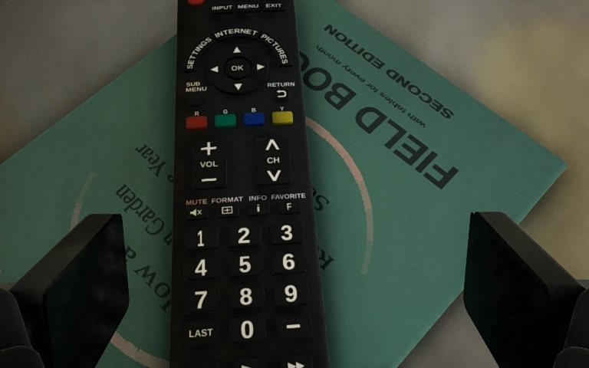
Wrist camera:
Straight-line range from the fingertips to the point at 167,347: 94 millimetres.
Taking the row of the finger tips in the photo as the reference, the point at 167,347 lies below it.
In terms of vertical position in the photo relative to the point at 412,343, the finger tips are further up.
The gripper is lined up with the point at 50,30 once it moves 118 millimetres to the left and 41 millimetres up.
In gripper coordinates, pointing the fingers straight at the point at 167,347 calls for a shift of 44 millimetres to the left and 61 millimetres down.
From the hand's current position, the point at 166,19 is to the left.
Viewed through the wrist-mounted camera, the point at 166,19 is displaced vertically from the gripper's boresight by 46 millimetres up.
